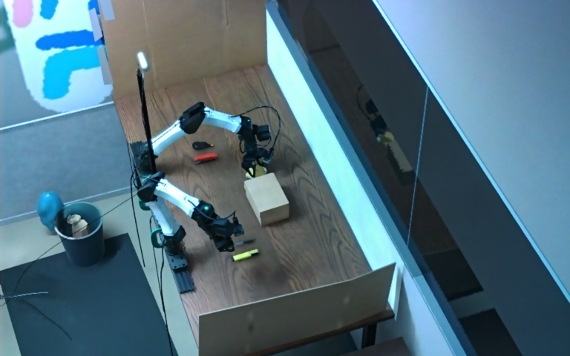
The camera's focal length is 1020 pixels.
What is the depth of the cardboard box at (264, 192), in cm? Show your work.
Real span ≈ 22.0 cm
Opposite edges: (257, 177), (278, 220)
Span in the image = √((278 - 257)² + (220 - 177)²) = 48 px
Depth = focal length · real span / span in the image = 1020 · 22.0 / 48 = 467.5 cm
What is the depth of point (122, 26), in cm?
475.1
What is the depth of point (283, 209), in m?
4.458
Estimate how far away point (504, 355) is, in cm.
325.1
